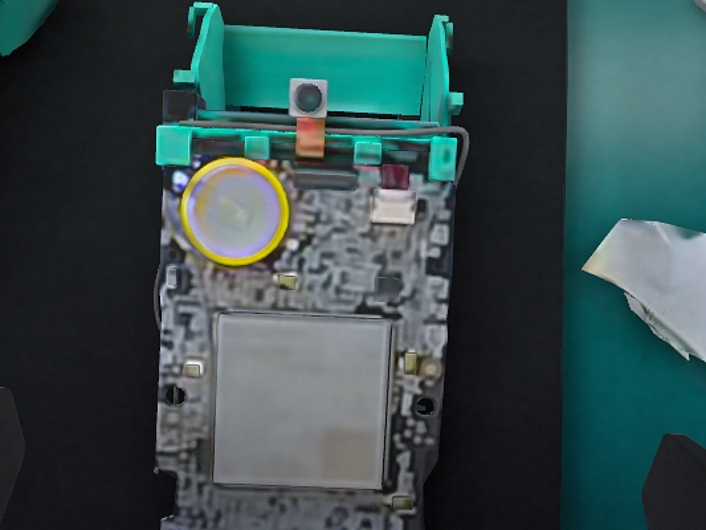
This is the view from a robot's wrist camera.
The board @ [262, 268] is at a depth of 6.3 inches.
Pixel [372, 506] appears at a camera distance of 6.6 inches.
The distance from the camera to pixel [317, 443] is 6.4 inches.
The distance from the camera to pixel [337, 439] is 6.4 inches.
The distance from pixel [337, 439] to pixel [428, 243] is 2.0 inches.
